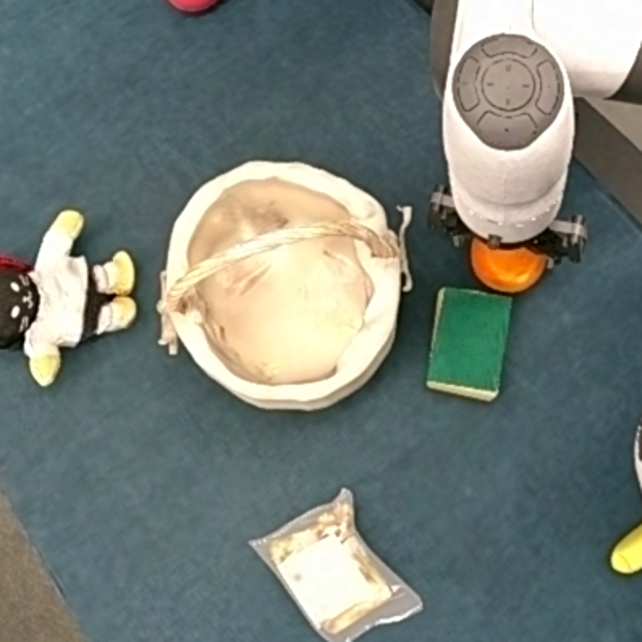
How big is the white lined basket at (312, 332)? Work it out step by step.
Actual size ≈ 22.0 cm
Edge pixels: (244, 400), (321, 169)
Size in the image = √((321 − 244)² + (400 − 169)²) = 243 px
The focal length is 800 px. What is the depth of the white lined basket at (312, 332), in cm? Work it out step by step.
Depth = focal length × actual size ÷ size in the image = 800 × 22.0 ÷ 243 = 72.4 cm
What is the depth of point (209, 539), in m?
0.741
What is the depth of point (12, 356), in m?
0.862
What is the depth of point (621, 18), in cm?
46.1
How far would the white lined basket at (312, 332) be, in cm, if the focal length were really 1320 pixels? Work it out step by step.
Depth = focal length × actual size ÷ size in the image = 1320 × 22.0 ÷ 243 = 119.5 cm
